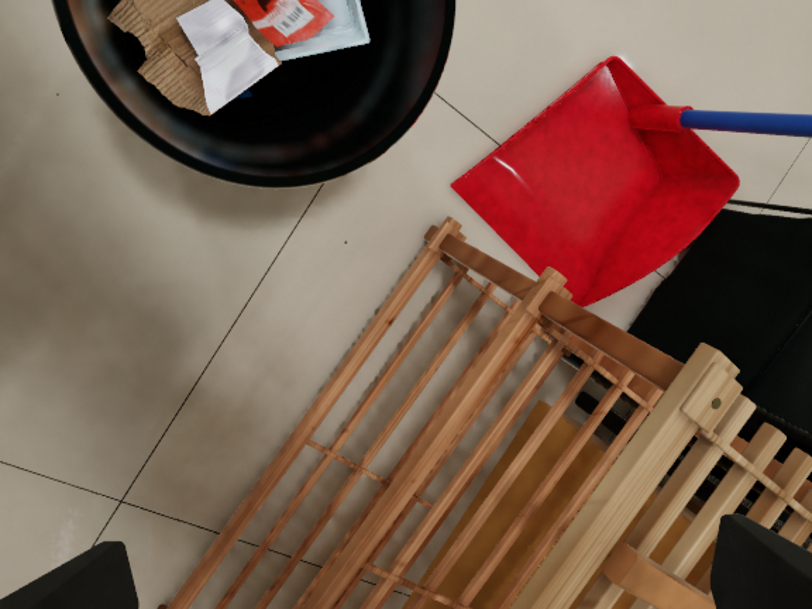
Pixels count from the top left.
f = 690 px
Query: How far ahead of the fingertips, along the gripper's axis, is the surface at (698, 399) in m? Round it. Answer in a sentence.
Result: The remaining forward travel before the fingers are even with the surface at (698, 399) is 0.29m.
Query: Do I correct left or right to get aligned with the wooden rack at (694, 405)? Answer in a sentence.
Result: Measured against the claw, the wooden rack lies right.
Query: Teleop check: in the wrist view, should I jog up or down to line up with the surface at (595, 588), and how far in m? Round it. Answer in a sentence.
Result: Viewed through the wrist-mounted camera, the surface at (595, 588) is displaced vertically from the gripper's boresight by 0.29m down.
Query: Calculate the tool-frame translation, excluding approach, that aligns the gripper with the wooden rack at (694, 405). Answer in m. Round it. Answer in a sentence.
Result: To center the wooden rack at (694, 405) on the tool axis, the gripper moves 0.16m to the right and 0.15m down.
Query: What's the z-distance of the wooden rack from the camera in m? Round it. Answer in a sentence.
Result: The estimated depth of the wooden rack from the camera is 0.43m.
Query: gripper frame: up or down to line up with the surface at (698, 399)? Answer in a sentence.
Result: In the tool frame, the vertical direction toward the surface at (698, 399) is down.
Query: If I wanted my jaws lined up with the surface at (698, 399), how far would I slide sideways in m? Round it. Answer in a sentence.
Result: The horizontal offset in the image from the tool tip to the surface at (698, 399) is 0.16m to the right.
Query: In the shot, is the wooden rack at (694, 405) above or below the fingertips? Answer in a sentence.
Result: In the shot, the wooden rack at (694, 405) is above the fingertips.
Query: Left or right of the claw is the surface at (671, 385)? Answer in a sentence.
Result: With respect to the fingers, the surface at (671, 385) is located on the right.
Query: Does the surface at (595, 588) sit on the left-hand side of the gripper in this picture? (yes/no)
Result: no
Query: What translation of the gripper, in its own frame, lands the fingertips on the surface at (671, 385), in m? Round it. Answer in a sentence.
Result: The fingertips will meet the surface at (671, 385) after a gripper-frame move of 0.15m to the right, 0.15m down and 0.31m forward.
